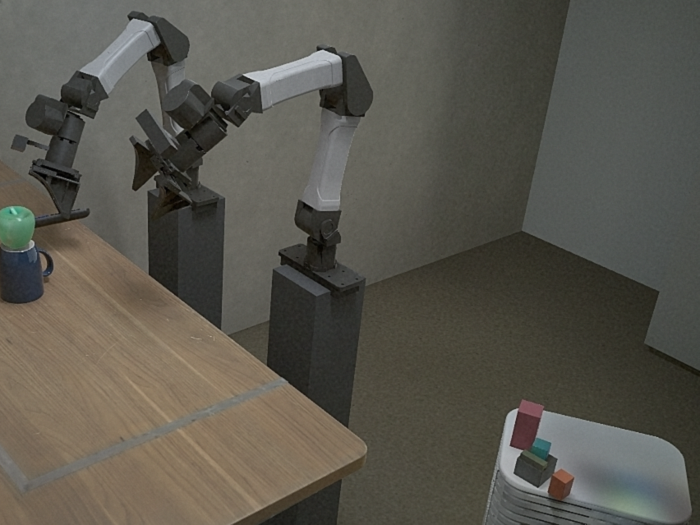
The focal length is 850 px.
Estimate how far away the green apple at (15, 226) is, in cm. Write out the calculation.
True span ≈ 7.9 cm
Opposite edges: (15, 206), (15, 248)
Span in the image = 248 − 206 = 42 px
Depth = focal length × true span / span in the image = 850 × 7.9 / 42 = 159.9 cm
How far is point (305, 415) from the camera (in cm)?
135.1
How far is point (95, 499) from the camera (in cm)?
115.9
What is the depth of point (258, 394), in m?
1.392
